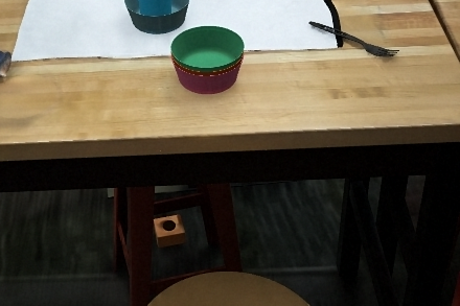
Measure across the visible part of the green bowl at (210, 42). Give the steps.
Actual span ≈ 12.0 cm
Edges: (170, 49), (243, 49)
Apparent span = 243 - 170 = 73 px
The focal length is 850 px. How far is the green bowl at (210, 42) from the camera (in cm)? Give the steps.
Depth = focal length * actual span / apparent span = 850 * 12.0 / 73 = 139.7 cm
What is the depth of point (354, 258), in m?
2.265
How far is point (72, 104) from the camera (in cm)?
139.8
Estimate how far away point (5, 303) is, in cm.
234.5
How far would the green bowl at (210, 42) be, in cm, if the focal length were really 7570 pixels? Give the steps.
Depth = focal length * actual span / apparent span = 7570 * 12.0 / 73 = 1244.4 cm
